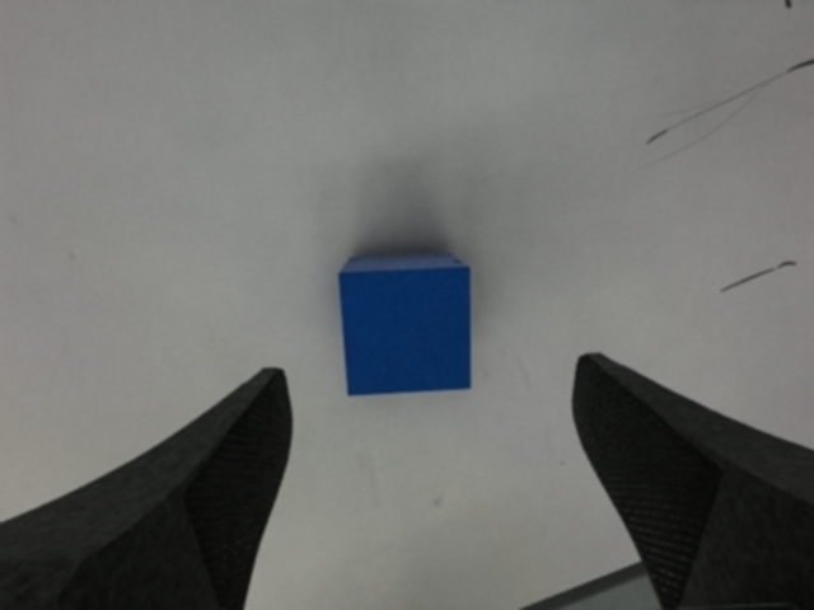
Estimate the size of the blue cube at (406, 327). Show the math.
Actual size ≈ 5.9 cm
Edge pixels: (403, 255), (410, 392)
Apparent size = √((410 - 403)² + (392 - 255)²) = 137 px
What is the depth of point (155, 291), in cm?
20.6
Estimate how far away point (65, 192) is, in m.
0.195
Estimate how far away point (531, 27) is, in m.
0.188
